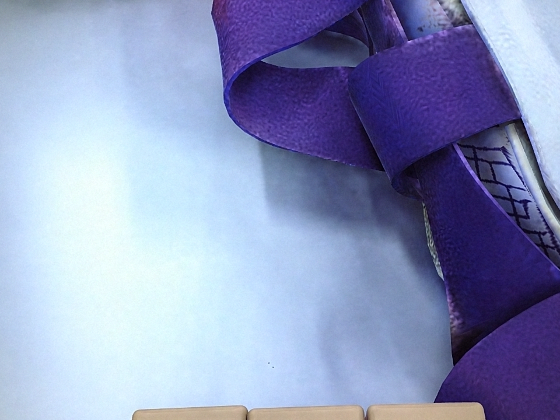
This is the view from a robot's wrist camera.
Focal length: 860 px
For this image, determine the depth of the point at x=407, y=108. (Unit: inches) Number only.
9.4
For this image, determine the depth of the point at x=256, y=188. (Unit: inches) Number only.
11.7
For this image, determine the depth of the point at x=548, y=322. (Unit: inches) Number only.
8.6
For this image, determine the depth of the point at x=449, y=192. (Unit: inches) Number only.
9.5
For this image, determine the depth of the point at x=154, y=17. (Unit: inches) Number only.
13.3
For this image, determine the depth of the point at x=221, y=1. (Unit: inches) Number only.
10.6
